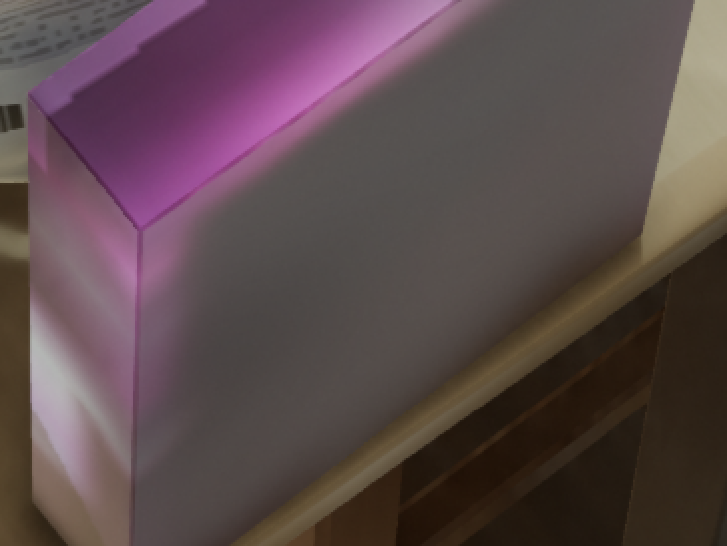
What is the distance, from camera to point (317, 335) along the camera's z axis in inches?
74.34

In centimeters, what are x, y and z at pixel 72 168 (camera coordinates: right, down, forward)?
(-7.1, -2.6, 171.8)

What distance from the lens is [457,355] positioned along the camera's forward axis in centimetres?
200.9

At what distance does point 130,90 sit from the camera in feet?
5.62

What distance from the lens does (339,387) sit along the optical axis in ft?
6.39

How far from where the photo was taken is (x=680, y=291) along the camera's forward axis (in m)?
2.38

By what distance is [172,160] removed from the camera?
1707 millimetres

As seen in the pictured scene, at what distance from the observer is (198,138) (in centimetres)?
170.9

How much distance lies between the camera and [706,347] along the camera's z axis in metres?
2.40

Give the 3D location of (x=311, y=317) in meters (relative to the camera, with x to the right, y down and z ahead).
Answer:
(-0.014, 0.012, 1.869)

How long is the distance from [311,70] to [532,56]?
109 mm

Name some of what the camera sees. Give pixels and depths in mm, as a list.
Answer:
- purple cereal box (331, 146): 1751 mm

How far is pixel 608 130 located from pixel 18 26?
16.4 cm
